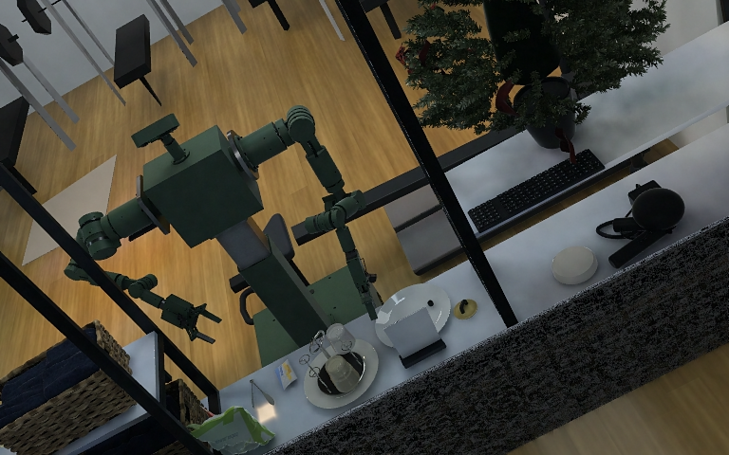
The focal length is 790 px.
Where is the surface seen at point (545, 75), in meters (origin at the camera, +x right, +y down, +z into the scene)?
(0.500, -0.422, 2.187)

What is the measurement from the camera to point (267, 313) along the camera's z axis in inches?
139.39

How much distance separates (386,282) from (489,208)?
156.3 cm

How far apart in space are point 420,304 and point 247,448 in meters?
0.752

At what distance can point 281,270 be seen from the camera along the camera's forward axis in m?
2.947

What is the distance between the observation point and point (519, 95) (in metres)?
2.383

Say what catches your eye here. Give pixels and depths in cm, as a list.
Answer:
- metal cup rack (327, 382): 265.5 cm
- sign stand (410, 342): 254.9 cm
- black keyboard (508, 205): 228.1 cm

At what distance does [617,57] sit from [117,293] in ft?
5.443

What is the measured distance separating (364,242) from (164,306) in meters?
1.472

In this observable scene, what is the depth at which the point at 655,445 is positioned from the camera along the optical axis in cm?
267.5

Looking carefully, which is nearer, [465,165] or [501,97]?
[501,97]

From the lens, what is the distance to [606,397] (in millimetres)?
2882

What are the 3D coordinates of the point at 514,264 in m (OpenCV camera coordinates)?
(0.513, 0.128, 2.697)

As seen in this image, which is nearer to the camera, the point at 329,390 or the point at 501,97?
the point at 501,97

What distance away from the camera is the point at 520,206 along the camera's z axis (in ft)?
7.400

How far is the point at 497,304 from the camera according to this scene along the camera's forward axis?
2.446 meters

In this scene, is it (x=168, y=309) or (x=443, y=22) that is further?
(x=168, y=309)

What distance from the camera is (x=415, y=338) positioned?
2543mm
